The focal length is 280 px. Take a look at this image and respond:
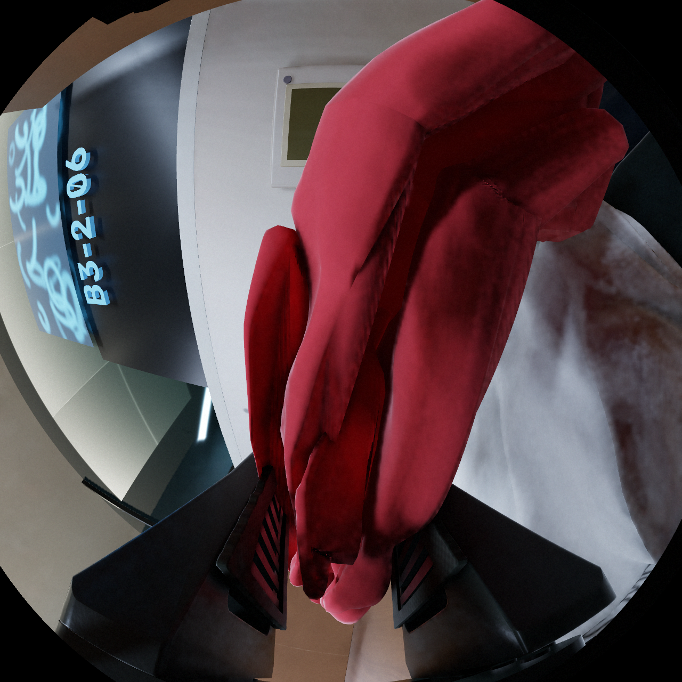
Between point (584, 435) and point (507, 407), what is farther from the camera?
point (507, 407)

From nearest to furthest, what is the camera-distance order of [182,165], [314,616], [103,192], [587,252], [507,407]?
[587,252]
[507,407]
[182,165]
[103,192]
[314,616]

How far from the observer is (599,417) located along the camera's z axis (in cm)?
6.3

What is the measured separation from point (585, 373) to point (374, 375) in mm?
88

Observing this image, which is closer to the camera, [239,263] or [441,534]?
[441,534]

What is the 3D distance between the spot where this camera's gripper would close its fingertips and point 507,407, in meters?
0.141

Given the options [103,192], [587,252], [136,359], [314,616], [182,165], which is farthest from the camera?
[314,616]

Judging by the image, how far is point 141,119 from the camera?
0.811ft

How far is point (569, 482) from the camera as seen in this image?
3.40 inches

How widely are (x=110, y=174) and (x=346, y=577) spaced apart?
56.1cm

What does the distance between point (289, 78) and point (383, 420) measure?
0.997 ft

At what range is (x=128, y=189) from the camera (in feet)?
1.008

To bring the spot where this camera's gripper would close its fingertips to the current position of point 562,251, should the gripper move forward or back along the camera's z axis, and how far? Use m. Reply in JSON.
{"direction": "forward", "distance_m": 0.022}

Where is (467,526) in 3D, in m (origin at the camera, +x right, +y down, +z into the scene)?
(0.022, 0.032, 0.038)

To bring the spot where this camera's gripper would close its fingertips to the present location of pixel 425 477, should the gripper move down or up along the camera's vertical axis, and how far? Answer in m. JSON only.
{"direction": "up", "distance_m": 0.020}

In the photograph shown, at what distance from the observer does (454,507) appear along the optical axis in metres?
0.044

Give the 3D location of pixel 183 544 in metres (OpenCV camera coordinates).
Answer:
(-0.024, 0.031, 0.030)

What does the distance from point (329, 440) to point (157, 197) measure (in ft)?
1.438

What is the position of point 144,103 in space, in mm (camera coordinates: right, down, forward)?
(-288, -349, 233)

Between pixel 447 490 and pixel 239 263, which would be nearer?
pixel 447 490

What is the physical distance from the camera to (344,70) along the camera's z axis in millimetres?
177

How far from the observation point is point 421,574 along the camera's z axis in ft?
0.140

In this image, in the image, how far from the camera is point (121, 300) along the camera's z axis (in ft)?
1.367

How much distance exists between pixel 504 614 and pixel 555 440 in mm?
119

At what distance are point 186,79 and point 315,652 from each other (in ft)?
5.265

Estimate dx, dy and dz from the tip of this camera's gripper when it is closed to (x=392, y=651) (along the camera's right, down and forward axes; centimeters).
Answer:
(9.7, 53.8, 19.2)

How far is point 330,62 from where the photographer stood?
0.182m
